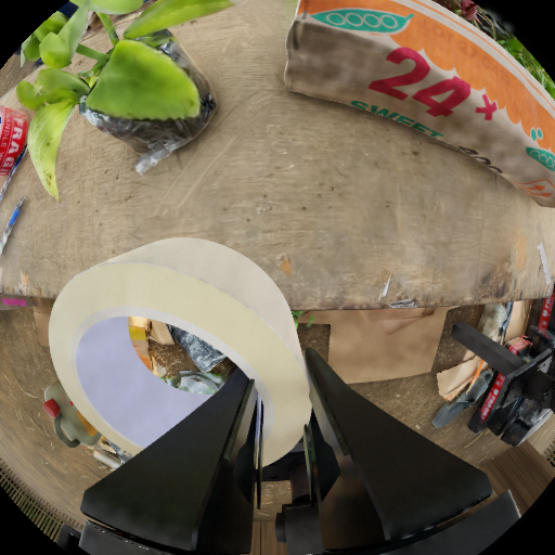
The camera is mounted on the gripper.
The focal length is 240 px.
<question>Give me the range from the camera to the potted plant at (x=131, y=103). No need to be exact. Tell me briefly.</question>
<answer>8 centimeters.</answer>
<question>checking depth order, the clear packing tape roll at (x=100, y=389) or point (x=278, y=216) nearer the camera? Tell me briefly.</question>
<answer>That's the clear packing tape roll at (x=100, y=389).</answer>
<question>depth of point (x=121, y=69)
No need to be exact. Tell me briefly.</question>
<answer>Approximately 7 centimeters.</answer>
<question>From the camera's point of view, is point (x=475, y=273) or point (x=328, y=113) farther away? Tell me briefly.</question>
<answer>Point (x=475, y=273) is farther.</answer>
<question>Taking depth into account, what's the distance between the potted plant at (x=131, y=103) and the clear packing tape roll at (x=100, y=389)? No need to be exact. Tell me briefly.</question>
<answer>That's roughly 14 centimeters.</answer>
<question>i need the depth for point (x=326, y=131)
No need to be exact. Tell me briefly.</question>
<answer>About 18 centimeters from the camera.</answer>
